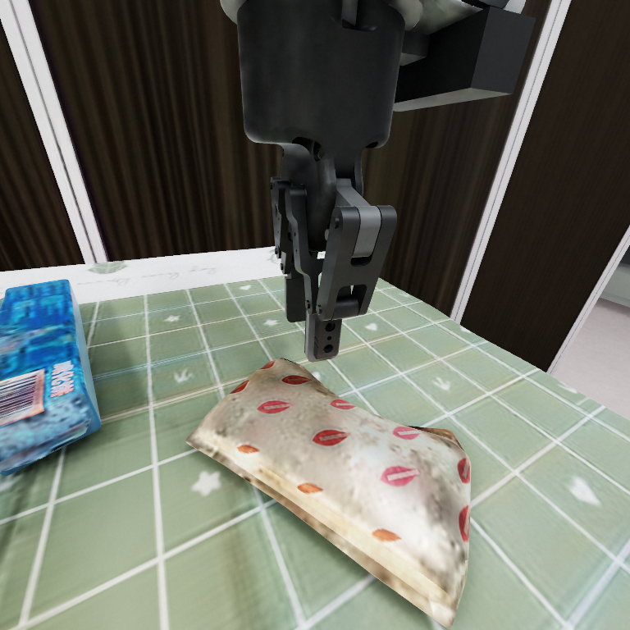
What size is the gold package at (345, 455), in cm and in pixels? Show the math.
Real size: about 14.6 cm
Opposite edges: (242, 382), (469, 543)
Size in pixels = sqrt((469 - 242)^2 + (543 - 382)^2) = 278 px
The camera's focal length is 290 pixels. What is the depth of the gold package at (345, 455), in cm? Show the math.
Depth = focal length * real size / size in pixels = 290 * 14.6 / 278 = 15.2 cm
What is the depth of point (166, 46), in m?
0.53
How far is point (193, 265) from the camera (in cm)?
46.1
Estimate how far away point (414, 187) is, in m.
0.71
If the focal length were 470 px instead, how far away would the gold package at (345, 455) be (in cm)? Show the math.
Depth = focal length * real size / size in pixels = 470 * 14.6 / 278 = 24.7 cm
